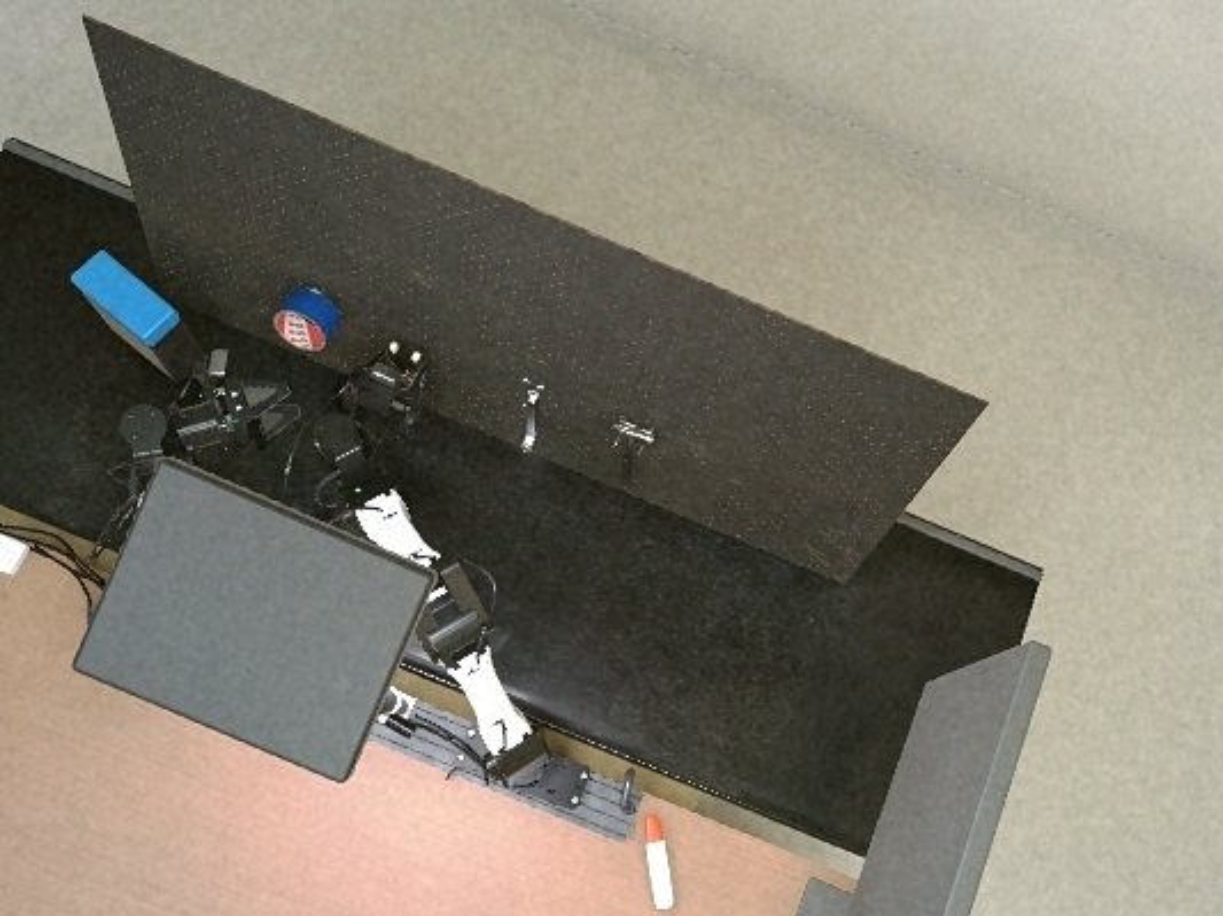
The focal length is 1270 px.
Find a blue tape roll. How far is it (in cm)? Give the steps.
Pixel: (310, 340)
Edge pixels: (282, 303), (330, 335)
Size in the image = sqrt((330 - 282)**2 + (335 - 303)**2) = 58 px
Real size ~ 8.1 cm
Depth = focal length * real size / size in the image = 1270 * 8.1 / 58 = 177.4 cm
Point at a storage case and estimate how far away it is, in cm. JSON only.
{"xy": [125, 292], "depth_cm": 186.8}
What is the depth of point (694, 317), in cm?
164.6
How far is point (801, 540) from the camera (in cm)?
203.8
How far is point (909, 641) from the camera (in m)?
2.106
